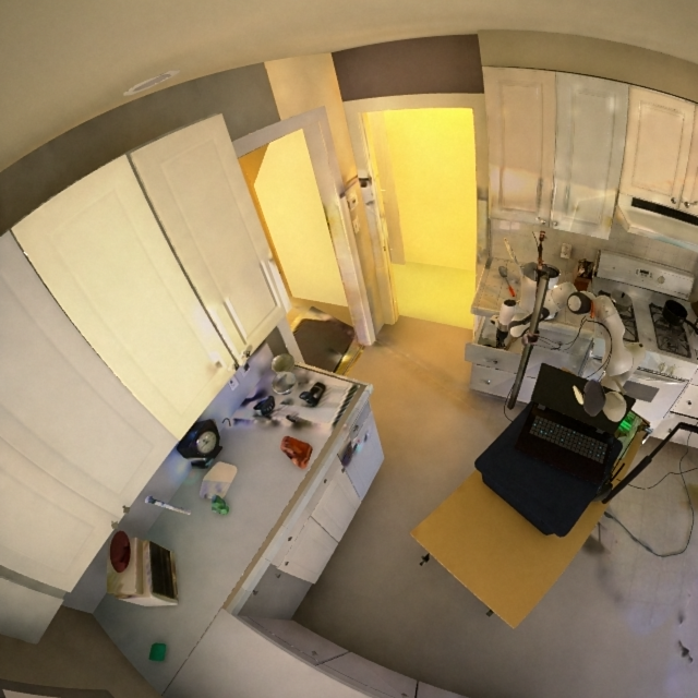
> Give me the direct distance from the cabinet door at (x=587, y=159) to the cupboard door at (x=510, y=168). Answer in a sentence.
The distance separating the cabinet door at (x=587, y=159) and the cupboard door at (x=510, y=168) is roughly 0.44 metres.
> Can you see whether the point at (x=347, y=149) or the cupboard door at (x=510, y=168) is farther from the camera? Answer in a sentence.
Of the point at (x=347, y=149) and the cupboard door at (x=510, y=168), the one sitting further away is the point at (x=347, y=149).
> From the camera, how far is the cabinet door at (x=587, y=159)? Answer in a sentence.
From where the picture was taken, the cabinet door at (x=587, y=159) is about 1.31 metres away.
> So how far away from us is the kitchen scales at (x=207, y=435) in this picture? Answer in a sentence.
The distance between the lens and the kitchen scales at (x=207, y=435) is 1.55 metres.
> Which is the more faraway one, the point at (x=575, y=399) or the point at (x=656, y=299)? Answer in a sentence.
For the point at (x=575, y=399) versus the point at (x=656, y=299), the deeper object is the point at (x=656, y=299).
